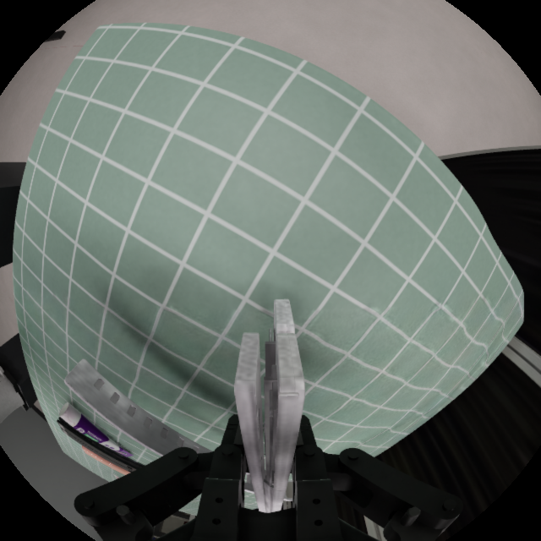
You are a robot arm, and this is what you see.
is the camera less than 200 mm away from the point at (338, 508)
Nope
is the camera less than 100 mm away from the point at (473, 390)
Nope
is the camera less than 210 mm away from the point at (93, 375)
Yep
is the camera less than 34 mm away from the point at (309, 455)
Nope
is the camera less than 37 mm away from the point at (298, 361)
Nope
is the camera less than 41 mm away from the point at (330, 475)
Nope
